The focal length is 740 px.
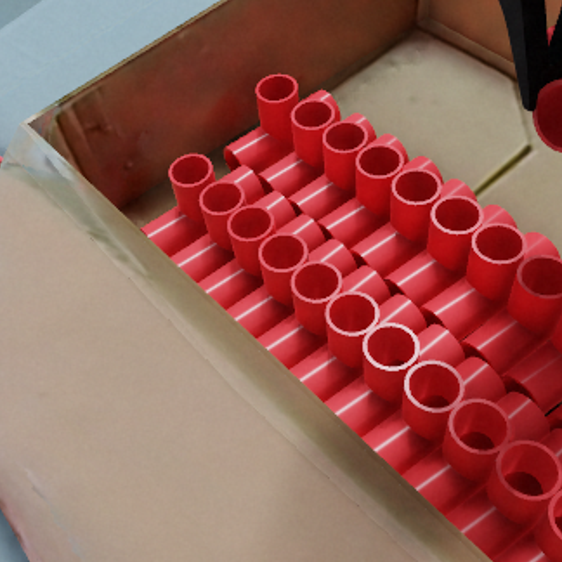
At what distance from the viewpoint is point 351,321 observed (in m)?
0.347

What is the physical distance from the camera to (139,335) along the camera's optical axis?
276 millimetres

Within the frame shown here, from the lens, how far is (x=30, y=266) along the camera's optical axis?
32.0 centimetres

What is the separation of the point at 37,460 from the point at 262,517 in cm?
10.8

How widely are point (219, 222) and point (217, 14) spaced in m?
0.114

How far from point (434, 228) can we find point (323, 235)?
0.234ft

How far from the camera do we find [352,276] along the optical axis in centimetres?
36.5

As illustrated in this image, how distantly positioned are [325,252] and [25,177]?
14.9cm

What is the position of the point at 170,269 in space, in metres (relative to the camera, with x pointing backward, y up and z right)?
(-0.291, 0.004, -0.044)

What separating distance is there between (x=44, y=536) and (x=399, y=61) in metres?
0.355

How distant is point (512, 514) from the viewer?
28.7 centimetres

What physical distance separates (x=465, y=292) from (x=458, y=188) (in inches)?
2.52

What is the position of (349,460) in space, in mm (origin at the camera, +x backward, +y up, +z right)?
(-233, -57, 21)

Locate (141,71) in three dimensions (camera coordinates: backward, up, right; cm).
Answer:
(-38.4, 10.8, -7.4)

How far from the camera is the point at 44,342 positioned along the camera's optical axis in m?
0.303

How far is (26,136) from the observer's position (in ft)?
1.156

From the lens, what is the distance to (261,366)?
25.8cm

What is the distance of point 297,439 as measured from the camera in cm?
23.5
